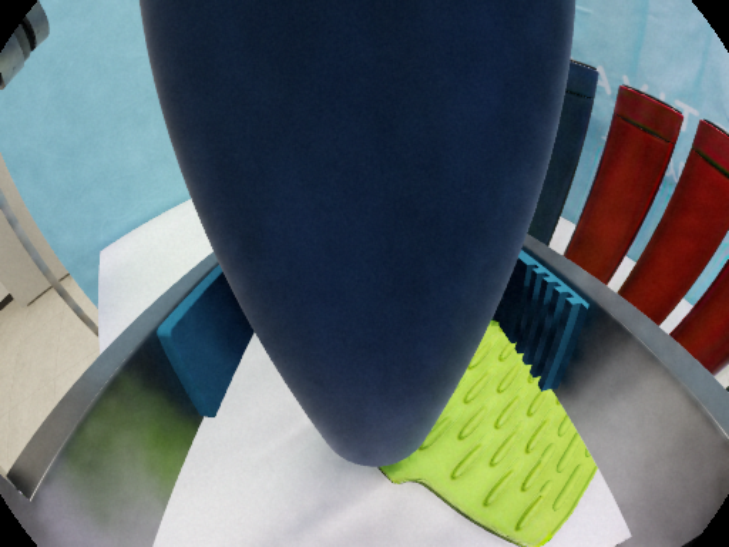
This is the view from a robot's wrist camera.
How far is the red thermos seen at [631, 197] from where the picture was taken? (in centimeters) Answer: 16.3 cm.
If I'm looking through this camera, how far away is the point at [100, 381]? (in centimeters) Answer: 2.6 cm.
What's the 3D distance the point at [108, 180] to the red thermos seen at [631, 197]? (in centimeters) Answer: 66.9 cm.
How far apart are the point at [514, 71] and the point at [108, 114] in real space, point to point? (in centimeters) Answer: 53.6 cm.
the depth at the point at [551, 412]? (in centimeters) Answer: 17.6 cm.
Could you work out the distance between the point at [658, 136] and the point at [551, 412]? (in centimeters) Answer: 22.8 cm.
